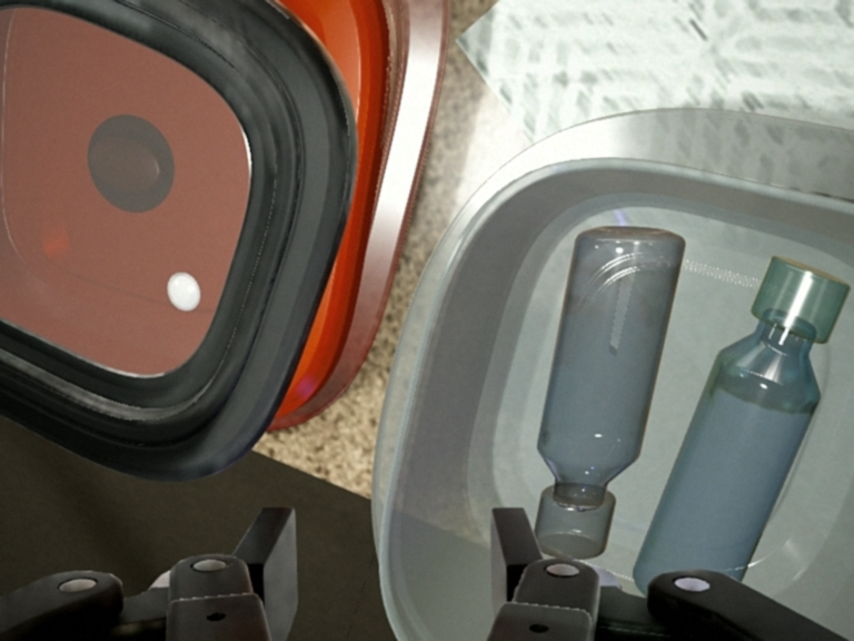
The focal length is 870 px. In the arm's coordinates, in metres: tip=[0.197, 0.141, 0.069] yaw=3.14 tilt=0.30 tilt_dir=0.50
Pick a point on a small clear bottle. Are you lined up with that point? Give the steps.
Small clear bottle: at (606, 299)
Spot straight below the gripper: (508, 384)
Error right in the picture ≈ 0.034 m
Error up in the picture ≈ 0.036 m
Picture right, in the arm's axes = (cos(yaw), sin(yaw)) = (cos(3.14), sin(3.14)) = (-1.000, 0.002)
Picture up, in the arm's axes = (-sin(yaw), cos(yaw)) = (-0.002, -1.000)
Move = error right × picture right + error up × picture up = 0.034 × (-1.000, 0.002) + 0.036 × (-0.002, -1.000) = (-0.034, -0.036) m
Target = tip + move = (0.197, 0.141) + (-0.034, -0.036) = (0.163, 0.105) m
Length of the move = √((-0.034)² + (-0.036)²) = 0.050 m
Lined up (within 0.02 m)? 0.050 ≥ 0.02, so no
